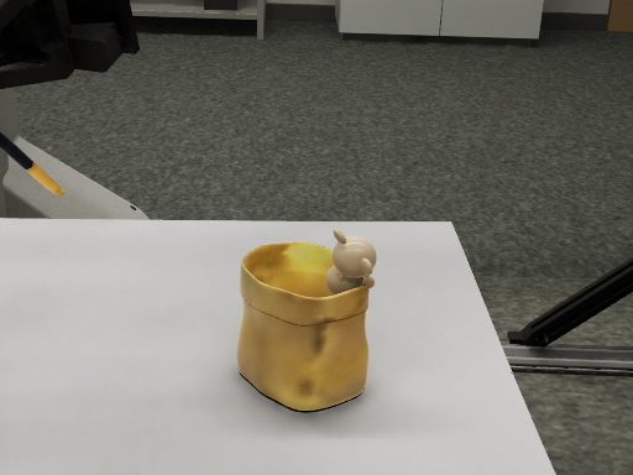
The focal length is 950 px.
Taking the surface at (11, 345) as the reference, the surface at (584, 350) is farther away by 1186 millimetres.
The distance from the camera to the yellow holder at pixel (327, 302) is 542 millimetres.
Measured from the camera, the farther of the black brush at pixel (6, 144) and the surface at (114, 325) is the surface at (114, 325).
The real-world distance between the black brush at pixel (6, 144) and the yellow holder at pixel (327, 302) is approximately 197 millimetres.
The surface at (522, 418) appears at a camera distance of 565 millimetres.
